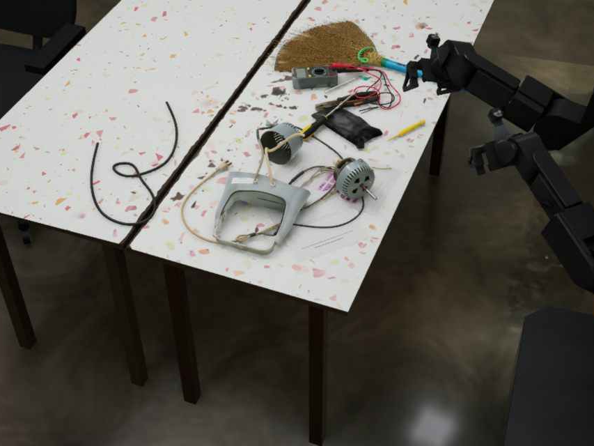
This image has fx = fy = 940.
1. the camera and the paper sheet at <304, 242> less than 4 metres apart?
Yep.
2. Do you think the broom at <306, 50> or the grey fan motor at <356, 181> is closer to the camera?
The grey fan motor.
3. Quick check: how far is the spot at <567, 442> from the paper sheet at <304, 242>, in m? Round it.
0.9 metres.
4. Distance from camera to the spot at <560, 100>: does it exceed 1 metre?
Yep.
5. What's the depth to the spot at <87, 221>, in m? Round it.
2.4 metres.
6. Identify the one closer to the camera: the spot at <15, 108> or the grey fan stand at <280, 194>.
The grey fan stand at <280, 194>.
7. please estimate depth for the spot at <191, 236>
I need it in m. Round it.
2.3 metres.
